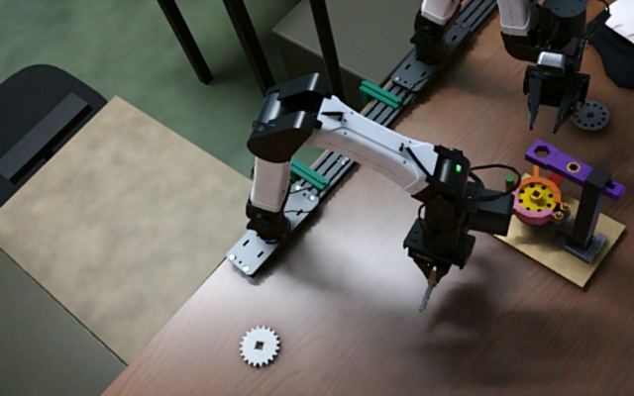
The 3D distance between the black post at (576, 243) and the spot at (358, 378) comes to 43.4 centimeters.
Measured in 3D, the distance from the gear at (252, 346) to the bracket at (580, 171) is 61.8 centimeters.
Measured from the camera, the wooden block peg at (431, 285) is 114.7 centimeters away.
Of the gear at (252, 346) and the bracket at (580, 171), the camera is closer to the bracket.
The z-distance from the camera to the spot at (429, 186) is 93.1 centimeters.
